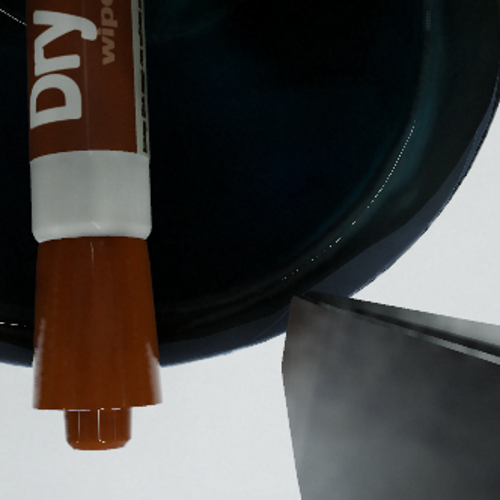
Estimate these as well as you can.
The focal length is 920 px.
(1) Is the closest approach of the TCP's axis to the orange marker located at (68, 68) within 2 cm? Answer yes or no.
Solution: yes
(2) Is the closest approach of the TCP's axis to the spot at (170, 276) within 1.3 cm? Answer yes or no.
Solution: no
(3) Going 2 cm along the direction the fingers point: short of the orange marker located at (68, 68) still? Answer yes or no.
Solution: yes
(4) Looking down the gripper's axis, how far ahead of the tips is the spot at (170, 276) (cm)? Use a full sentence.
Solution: Projected onto the approach axis, the distance from the fingertips to the spot at (170, 276) comes to 3.5 cm.
